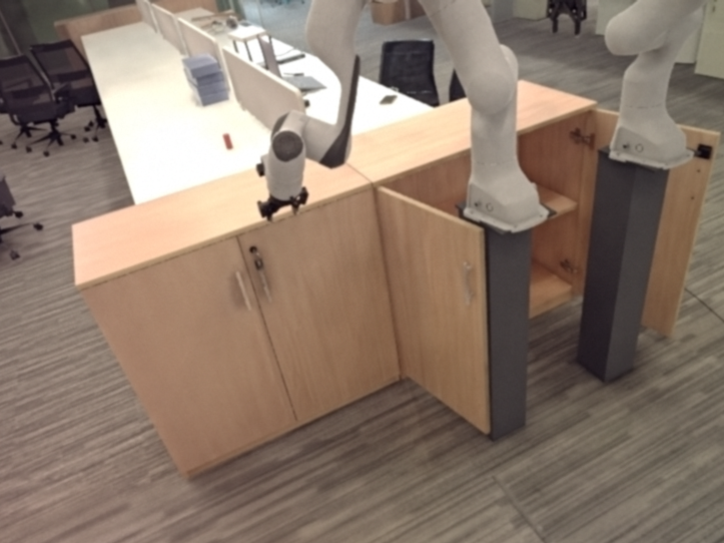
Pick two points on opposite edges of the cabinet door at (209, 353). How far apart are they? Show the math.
Actual span ≈ 44.4 cm
Endpoints: (130, 382), (268, 333)
Span in the image = sqrt((268 - 130)^2 + (382 - 333)^2) = 146 px
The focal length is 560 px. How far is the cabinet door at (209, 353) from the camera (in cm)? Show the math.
Distance from the camera = focal length * actual span / span in the image = 560 * 44.4 / 146 = 170.3 cm
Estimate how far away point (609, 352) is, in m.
1.977
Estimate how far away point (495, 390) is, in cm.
178.9
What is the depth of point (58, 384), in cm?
255.9
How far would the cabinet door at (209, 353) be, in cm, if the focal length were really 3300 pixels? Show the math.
Distance from the camera = focal length * actual span / span in the image = 3300 * 44.4 / 146 = 1003.6 cm
